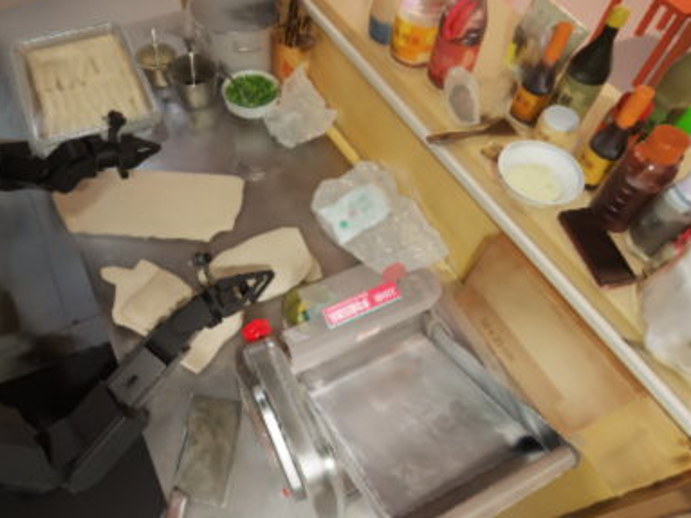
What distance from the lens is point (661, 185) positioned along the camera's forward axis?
0.972m

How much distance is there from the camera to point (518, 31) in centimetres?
124.1

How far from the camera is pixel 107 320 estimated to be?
1194 mm

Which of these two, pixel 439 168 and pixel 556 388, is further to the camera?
pixel 439 168

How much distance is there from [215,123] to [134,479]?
1.055 metres

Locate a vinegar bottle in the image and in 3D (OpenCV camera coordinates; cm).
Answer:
[580,92], at (46.8, -33.4, 109.7)

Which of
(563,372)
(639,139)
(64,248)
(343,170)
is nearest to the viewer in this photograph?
(563,372)

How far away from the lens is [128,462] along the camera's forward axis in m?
1.525

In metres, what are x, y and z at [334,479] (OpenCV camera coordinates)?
(-0.016, 0.300, 0.739)

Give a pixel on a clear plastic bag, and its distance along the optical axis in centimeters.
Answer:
(298, 100), 154.7 centimeters

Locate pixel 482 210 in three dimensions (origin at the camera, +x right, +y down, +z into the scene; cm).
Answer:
(29.0, -10.4, 115.8)

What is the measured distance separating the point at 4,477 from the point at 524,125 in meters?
1.212

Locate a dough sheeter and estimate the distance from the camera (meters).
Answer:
[428, 435], 0.760 meters

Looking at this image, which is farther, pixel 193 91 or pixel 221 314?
pixel 193 91

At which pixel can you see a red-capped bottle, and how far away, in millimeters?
(460, 42), 1177 millimeters

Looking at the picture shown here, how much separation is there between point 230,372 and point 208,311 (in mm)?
243

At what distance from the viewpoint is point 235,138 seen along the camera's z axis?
60.83 inches

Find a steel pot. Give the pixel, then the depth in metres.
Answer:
(246, 13), 1.729 metres

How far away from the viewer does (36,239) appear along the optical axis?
2.189 m

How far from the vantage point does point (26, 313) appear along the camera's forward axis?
2.005 m

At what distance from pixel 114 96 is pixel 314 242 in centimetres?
77.9

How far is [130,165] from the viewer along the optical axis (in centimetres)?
112.8
